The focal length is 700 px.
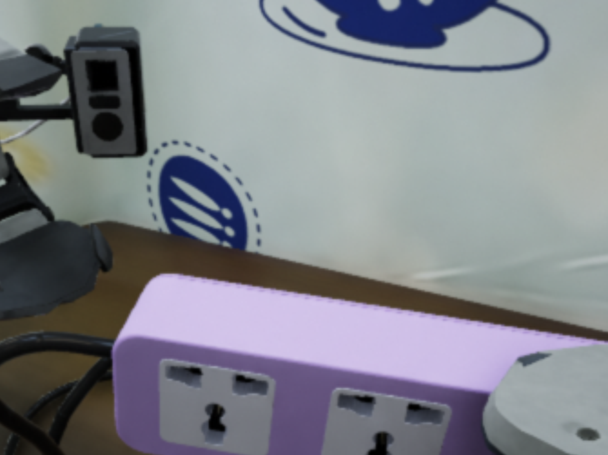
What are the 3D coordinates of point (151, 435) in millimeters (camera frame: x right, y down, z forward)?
(-47, 64, 214)

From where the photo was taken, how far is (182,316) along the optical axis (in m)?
0.203

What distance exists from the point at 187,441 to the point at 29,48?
149 millimetres

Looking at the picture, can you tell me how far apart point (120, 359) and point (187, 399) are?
0.023m

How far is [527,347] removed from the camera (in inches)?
8.15

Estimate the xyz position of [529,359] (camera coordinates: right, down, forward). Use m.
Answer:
(0.062, 0.036, 0.192)

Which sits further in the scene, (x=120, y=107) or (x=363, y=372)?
(x=120, y=107)

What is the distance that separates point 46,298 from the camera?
28.3 cm

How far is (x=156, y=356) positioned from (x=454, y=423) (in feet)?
0.282

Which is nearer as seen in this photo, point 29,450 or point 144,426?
point 144,426

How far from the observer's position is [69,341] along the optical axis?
21.6 cm

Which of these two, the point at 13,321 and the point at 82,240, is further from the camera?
the point at 13,321

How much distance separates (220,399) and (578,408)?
3.81 inches

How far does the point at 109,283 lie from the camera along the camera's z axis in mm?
604

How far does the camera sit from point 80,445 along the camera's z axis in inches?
17.57

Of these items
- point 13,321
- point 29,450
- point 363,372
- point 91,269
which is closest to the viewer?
point 363,372

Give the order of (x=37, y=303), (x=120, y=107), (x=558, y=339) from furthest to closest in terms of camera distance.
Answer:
(x=120, y=107) > (x=37, y=303) > (x=558, y=339)

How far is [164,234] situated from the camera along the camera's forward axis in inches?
26.07

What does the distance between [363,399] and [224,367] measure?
0.057m

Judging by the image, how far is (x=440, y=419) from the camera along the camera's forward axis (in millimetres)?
198

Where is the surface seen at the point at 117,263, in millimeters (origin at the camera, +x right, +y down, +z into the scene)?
(-169, 33, 630)

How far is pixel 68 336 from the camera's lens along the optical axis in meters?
0.216

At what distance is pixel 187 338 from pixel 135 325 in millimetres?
16
